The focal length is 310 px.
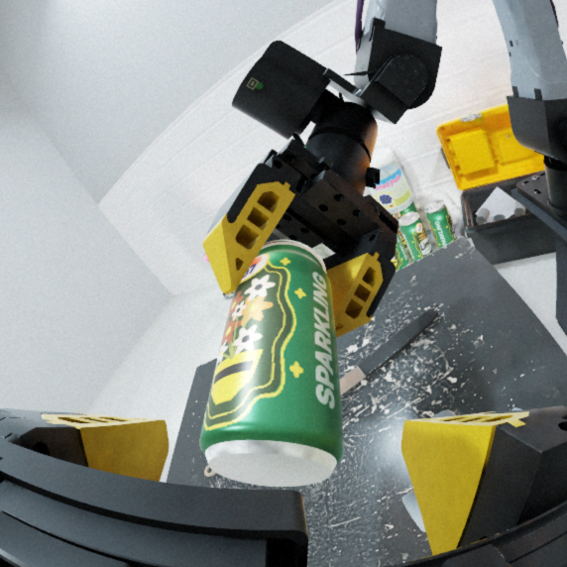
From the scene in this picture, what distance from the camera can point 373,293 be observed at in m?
0.191

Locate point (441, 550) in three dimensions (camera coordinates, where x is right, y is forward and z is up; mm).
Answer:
(48, 62, -81)

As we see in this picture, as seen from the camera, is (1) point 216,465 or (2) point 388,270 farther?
(2) point 388,270

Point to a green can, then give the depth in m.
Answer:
[251,411], 0.097 m

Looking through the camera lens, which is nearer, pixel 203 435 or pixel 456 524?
pixel 456 524

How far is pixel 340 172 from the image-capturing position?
19.5 cm

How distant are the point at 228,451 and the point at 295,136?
282mm

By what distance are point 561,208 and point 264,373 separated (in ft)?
1.243

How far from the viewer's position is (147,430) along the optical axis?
9.4 centimetres

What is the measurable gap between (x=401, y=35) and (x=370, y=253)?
17.4 centimetres

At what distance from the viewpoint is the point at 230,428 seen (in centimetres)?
9.4

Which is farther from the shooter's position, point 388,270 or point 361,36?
point 361,36

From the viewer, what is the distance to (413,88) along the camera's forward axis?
0.186 meters

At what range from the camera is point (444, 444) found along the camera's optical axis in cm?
7.6

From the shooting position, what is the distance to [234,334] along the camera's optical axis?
0.429 ft

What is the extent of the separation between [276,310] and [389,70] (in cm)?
18.8

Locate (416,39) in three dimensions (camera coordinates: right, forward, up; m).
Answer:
(0.102, 0.173, 0.186)

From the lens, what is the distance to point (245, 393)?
0.339 feet
